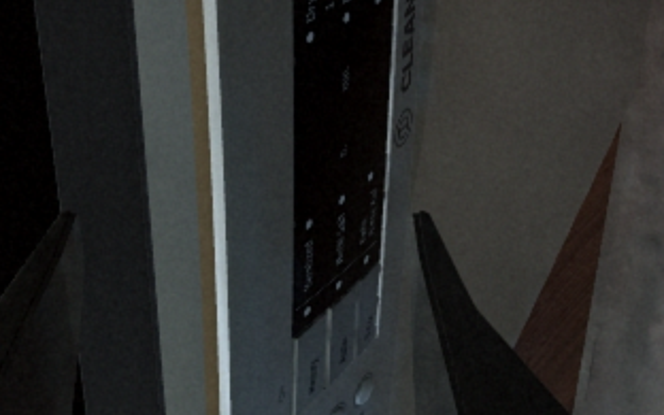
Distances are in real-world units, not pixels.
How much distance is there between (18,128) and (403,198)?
614 millimetres

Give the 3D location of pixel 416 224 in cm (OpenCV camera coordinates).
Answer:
(1.4, 0.3, 18.6)

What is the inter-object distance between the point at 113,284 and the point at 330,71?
0.253 ft

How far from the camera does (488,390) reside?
0.494 feet

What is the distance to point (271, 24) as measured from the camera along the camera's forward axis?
0.776ft

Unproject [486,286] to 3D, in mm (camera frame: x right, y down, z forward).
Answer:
(75, 38, 532)

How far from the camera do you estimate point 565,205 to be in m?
0.711

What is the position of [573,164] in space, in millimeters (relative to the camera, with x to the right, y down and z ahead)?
(157, -28, 704)

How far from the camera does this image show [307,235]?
0.918 feet

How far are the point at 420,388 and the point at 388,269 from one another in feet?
0.497

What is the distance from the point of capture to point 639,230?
44.28 inches

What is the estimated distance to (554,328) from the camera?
3.302ft

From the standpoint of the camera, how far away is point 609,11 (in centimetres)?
69.6

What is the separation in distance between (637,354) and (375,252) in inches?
37.24

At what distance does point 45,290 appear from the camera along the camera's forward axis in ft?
0.558

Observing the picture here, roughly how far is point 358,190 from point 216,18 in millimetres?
88

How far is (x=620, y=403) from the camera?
1242 millimetres
